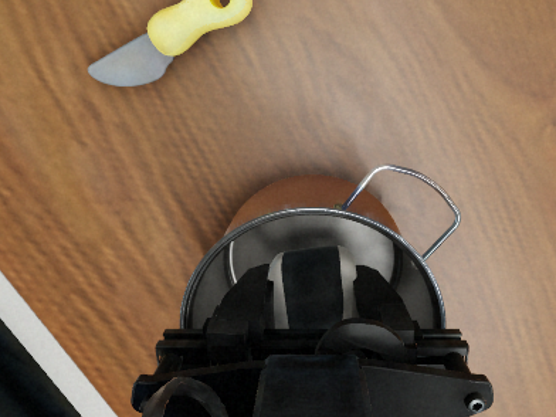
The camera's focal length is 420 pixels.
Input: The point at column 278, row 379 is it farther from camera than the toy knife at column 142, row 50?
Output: nope
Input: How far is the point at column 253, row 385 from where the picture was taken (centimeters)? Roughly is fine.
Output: approx. 12 cm
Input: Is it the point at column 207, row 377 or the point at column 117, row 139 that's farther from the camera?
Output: the point at column 117, row 139
